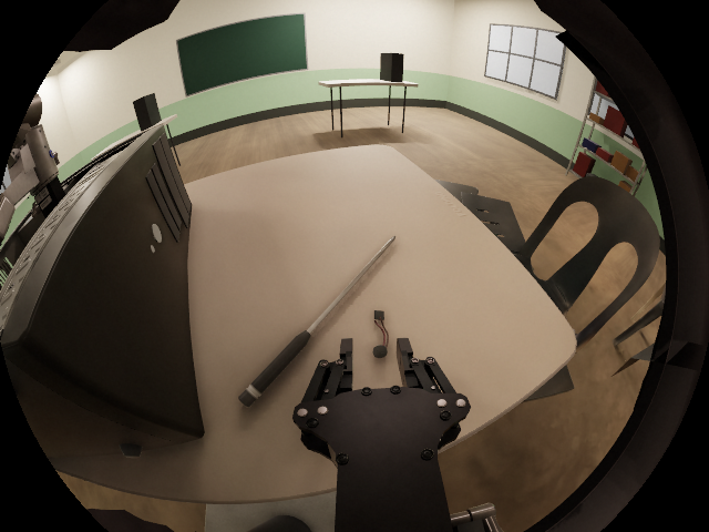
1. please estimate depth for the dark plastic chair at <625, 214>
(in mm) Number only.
367
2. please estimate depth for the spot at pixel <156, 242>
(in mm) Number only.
201
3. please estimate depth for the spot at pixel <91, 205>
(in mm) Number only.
95
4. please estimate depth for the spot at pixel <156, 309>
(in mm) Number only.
163
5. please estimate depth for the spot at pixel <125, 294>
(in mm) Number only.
122
